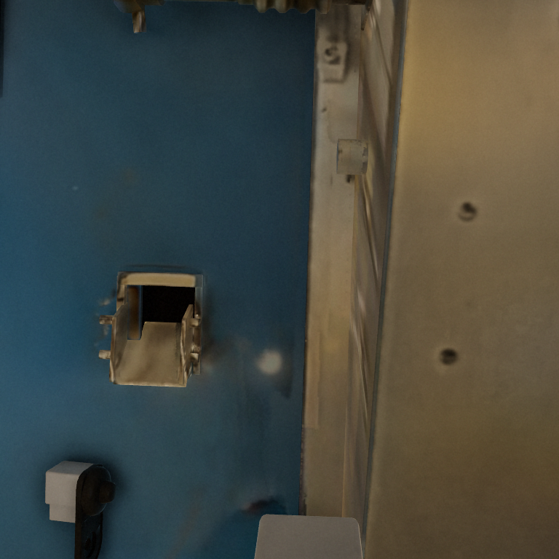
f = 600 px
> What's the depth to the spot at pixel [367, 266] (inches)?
8.7
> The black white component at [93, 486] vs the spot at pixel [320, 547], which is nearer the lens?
spot at pixel [320, 547]
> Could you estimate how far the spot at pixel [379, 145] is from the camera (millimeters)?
199
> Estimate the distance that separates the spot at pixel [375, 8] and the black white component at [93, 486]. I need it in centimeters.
25.3
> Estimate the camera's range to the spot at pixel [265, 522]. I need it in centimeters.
10.8
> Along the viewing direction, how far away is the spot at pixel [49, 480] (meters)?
0.305
